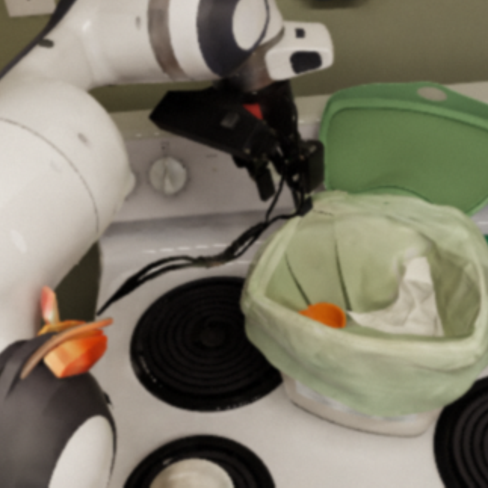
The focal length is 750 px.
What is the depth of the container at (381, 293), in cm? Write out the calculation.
Real size ~ 25.7 cm
Opposite edges: (330, 397), (427, 202)
Apparent size = sqrt((427 - 330)**2 + (397 - 202)**2) = 218 px
Distance from the camera = focal length * real size / apparent size = 750 * 25.7 / 218 = 88.4 cm
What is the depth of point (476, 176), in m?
0.97
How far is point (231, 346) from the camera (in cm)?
105.8
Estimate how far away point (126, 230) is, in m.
1.20
